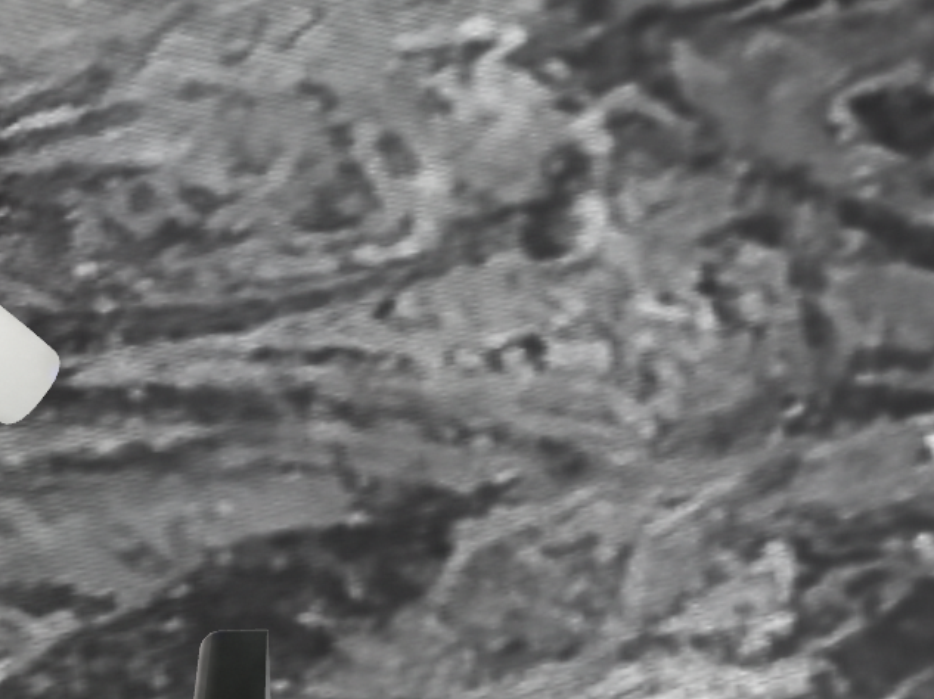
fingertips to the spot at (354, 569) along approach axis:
0.223 m
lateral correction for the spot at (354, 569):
left
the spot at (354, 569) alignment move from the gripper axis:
left: 0.020 m, down: 0.074 m
